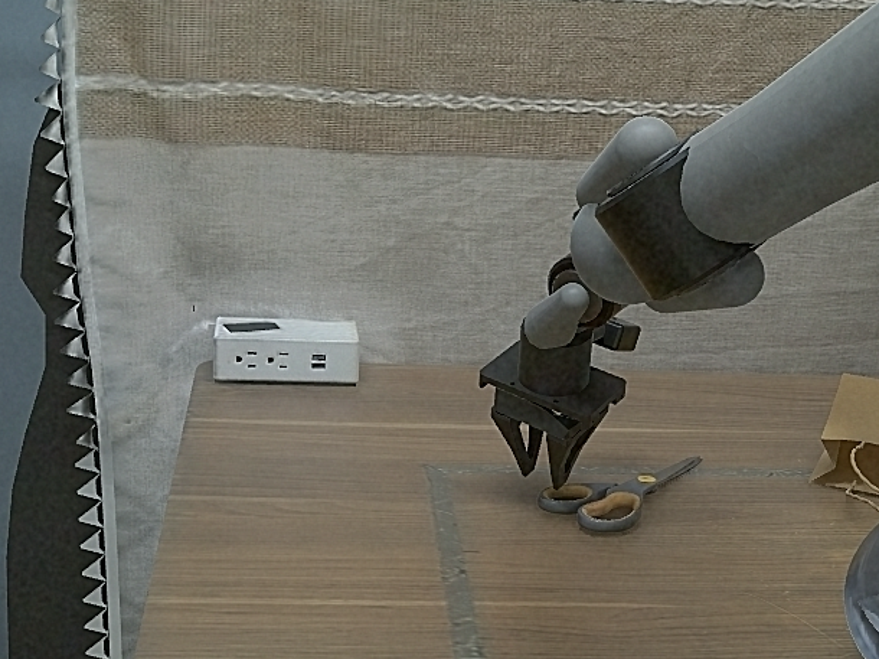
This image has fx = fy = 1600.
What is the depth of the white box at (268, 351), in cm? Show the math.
Physical span: about 13.9 cm
Edges: (213, 350), (359, 353)
Span in the image = sqrt((359 - 213)^2 + (353 - 350)^2) = 146 px
Depth = focal length * physical span / span in the image = 1600 * 13.9 / 146 = 152.3 cm
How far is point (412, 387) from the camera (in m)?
1.561
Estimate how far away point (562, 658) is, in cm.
107.6
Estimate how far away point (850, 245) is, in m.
1.643
